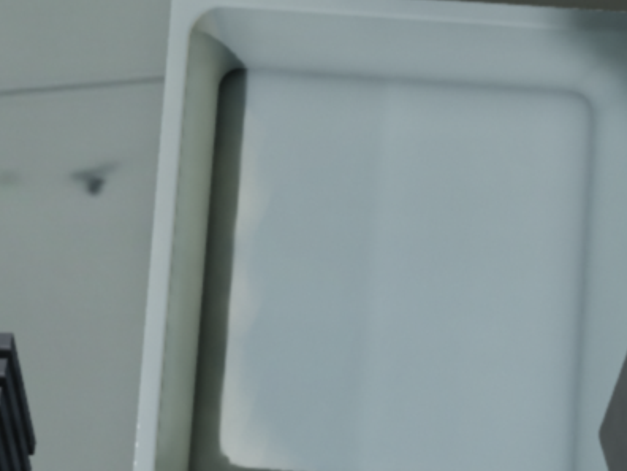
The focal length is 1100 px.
distance from the white plastic tray at <414, 357> to the surface at <496, 86> is roughly 0.16m
When the surface at <623, 392> and the surface at <496, 86> are compared by distance to the camera, the closer is the surface at <623, 392>.
The estimated depth of the white plastic tray at <414, 357> from the camera is 0.62m.
The z-distance from the camera to the surface at <352, 321> is 0.62m.
Of the surface at <339, 411> and the surface at <159, 390>, the camera is farther from the surface at <339, 411>.
The distance from the camera to the surface at <619, 146> is 0.60m.
The surface at <254, 11> appears at a camera distance of 0.56m.
